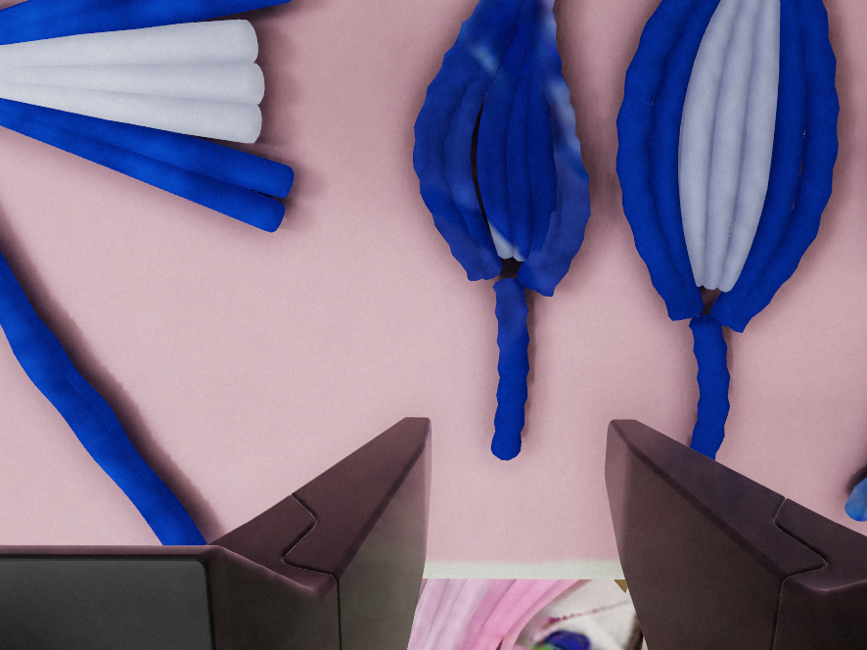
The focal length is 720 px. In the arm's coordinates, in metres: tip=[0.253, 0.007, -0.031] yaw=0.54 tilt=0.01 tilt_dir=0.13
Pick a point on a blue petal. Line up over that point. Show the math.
Blue petal: pixel (510, 22)
Spot straight below the gripper: (509, 387)
Error right in the picture: about -0.002 m
Error up in the picture: about 0.064 m
Picture right, in the arm's axes = (cos(yaw), sin(yaw)) = (cos(0.54), sin(0.54)) = (0.858, 0.514)
Picture up, in the arm's axes = (-sin(yaw), cos(yaw)) = (-0.514, 0.858)
Move = error right * picture right + error up * picture up = -0.002 * (0.858, 0.514) + 0.064 * (-0.514, 0.858) = (-0.035, 0.054) m
Goal = tip + move = (0.253, 0.007) + (-0.035, 0.054) = (0.218, 0.061) m
Distance to move = sqrt((-0.035)^2 + 0.054^2) = 0.064 m
Lined up to begin with (within 0.02 m)? 0.064 >= 0.02, so no
